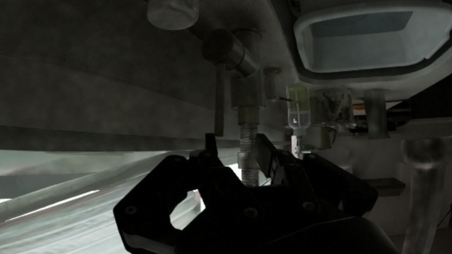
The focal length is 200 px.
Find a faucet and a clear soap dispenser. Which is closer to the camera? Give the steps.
Faucet: at (242, 100), depth ≈ 25.9 cm
Clear soap dispenser: at (300, 116), depth ≈ 50.3 cm
Compare the depths: 25.9 < 50.3
Closer: faucet
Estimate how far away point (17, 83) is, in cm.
10.0
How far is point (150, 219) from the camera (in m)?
0.072
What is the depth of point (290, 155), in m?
0.123
